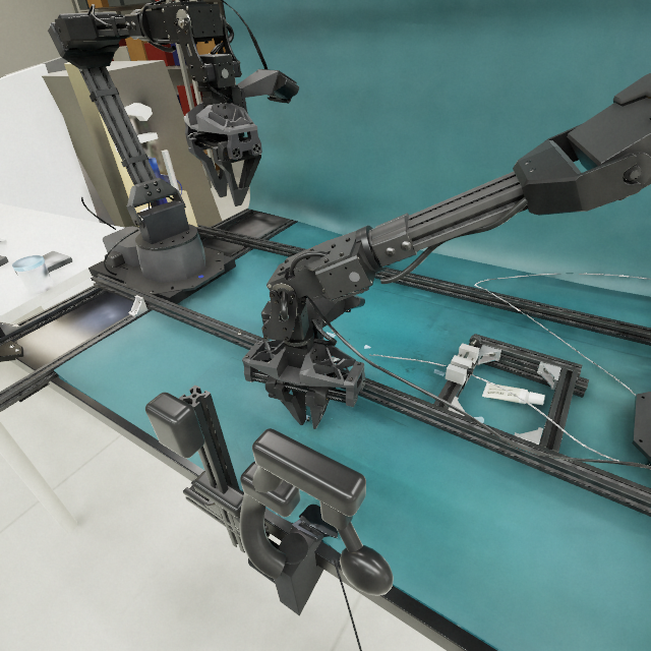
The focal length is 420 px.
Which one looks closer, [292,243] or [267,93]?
[267,93]

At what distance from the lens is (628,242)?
2.522 feet

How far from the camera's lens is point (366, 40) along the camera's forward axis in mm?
831

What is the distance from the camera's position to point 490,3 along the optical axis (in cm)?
69.7

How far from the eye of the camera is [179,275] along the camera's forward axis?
842 millimetres

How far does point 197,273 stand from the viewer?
0.869 meters

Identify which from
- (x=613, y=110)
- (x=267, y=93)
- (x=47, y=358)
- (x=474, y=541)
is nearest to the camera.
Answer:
(x=613, y=110)

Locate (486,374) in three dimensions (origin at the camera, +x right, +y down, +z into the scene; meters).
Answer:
(0.245, 0.075, 0.633)

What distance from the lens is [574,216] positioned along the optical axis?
79.4cm

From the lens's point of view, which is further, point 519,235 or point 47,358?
point 519,235

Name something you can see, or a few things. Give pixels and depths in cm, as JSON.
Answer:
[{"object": "tub", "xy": [32, 278], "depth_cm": 92.6}]

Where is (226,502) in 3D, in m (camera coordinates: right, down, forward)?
(-0.099, 0.178, 0.417)

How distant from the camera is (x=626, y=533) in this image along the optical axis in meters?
0.432

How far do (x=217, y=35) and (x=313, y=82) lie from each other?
1.552ft

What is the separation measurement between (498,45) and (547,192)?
57.9 cm

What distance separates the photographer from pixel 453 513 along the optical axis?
0.461 meters

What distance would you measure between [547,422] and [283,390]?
326 millimetres

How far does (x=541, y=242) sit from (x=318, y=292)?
63.1 cm
